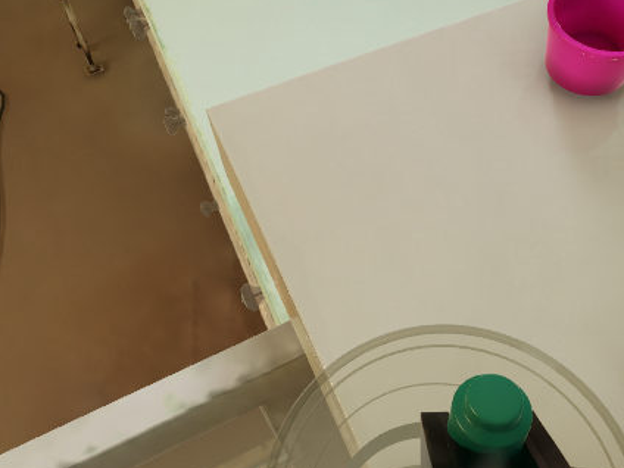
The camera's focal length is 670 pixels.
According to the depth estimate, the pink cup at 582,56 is 31cm from the camera.
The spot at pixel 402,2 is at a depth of 68cm.
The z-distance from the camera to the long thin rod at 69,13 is 169cm.
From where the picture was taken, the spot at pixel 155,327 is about 148cm away.
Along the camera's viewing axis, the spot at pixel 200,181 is 166cm out.
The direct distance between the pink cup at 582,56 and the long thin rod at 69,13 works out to 161cm.
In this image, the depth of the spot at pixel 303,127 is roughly 34cm.
